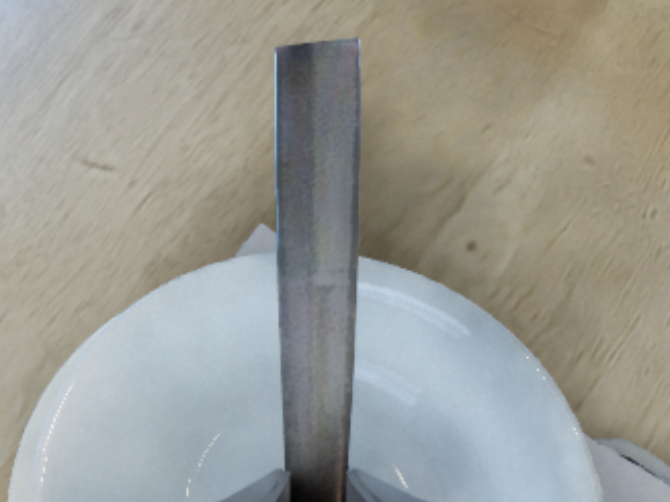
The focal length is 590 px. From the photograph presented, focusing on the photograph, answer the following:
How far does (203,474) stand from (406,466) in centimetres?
5.6

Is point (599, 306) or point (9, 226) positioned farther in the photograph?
point (9, 226)

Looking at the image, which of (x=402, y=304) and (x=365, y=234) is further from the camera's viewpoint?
(x=365, y=234)

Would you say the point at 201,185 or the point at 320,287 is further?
the point at 201,185

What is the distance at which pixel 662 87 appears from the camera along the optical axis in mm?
171

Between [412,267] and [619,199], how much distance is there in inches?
2.66

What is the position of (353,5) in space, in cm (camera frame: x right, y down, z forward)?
(0.7, -8.6, 19.6)

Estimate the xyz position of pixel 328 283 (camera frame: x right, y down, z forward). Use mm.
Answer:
(-1, 6, 109)

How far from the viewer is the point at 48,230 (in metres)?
0.20

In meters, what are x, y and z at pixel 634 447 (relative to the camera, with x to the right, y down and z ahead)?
(0.084, 0.056, 0.146)

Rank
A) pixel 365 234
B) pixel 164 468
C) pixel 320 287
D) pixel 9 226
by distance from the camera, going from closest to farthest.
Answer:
pixel 320 287
pixel 164 468
pixel 365 234
pixel 9 226

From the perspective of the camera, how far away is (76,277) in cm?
18.9

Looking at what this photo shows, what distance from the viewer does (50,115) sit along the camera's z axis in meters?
0.21

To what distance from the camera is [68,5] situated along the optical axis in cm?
21.9

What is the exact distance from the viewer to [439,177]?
177 millimetres

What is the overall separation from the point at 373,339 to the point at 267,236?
0.165 ft

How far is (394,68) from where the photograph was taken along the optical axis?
187 millimetres

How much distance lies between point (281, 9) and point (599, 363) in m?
0.16

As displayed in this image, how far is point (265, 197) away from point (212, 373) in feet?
0.20

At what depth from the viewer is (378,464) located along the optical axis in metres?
0.15

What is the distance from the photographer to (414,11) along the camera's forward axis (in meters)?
0.19

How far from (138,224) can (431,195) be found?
9.6cm

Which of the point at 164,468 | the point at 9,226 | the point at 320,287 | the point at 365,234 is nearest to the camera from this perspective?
the point at 320,287
